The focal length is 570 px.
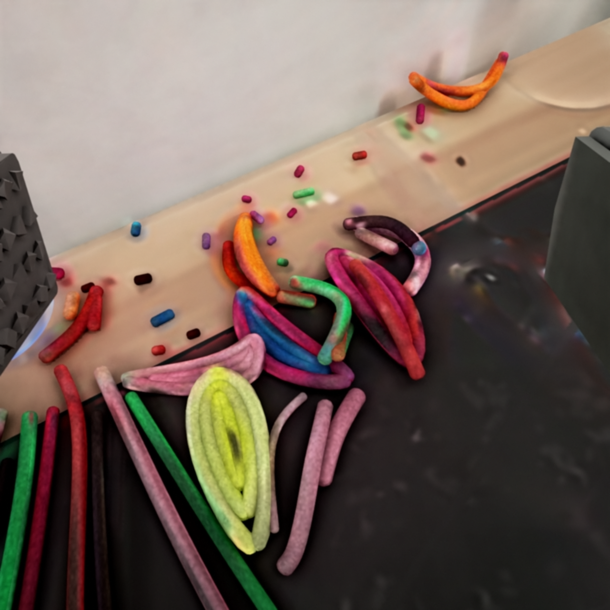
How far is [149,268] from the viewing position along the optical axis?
269mm

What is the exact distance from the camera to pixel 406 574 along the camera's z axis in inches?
7.30

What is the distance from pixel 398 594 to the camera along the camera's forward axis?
0.18m

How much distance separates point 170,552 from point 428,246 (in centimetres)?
16.3

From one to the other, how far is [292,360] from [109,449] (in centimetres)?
7.8

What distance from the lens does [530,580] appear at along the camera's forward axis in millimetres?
181

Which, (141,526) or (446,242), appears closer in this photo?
(141,526)

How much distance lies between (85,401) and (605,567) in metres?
0.20

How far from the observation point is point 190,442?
0.691ft

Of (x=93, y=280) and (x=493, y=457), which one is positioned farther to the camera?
(x=93, y=280)

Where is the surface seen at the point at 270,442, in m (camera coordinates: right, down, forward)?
(-0.013, 0.051, 0.209)

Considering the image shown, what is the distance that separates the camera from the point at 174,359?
0.777 feet

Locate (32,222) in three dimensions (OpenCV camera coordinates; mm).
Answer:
(-42, -13, 89)

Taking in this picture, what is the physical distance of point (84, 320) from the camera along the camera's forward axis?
0.25 metres

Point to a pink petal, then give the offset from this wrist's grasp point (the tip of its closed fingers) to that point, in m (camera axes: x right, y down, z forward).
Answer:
[249,357], offset (-0.020, 0.035, 0.132)

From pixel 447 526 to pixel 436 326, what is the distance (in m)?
0.08

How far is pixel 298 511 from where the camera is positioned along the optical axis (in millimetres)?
192

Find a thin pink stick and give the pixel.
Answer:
(130, 440)

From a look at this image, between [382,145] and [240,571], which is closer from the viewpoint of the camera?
[240,571]

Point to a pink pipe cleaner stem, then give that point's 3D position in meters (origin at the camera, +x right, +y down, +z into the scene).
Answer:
(297, 546), at (-0.003, 0.079, 0.187)
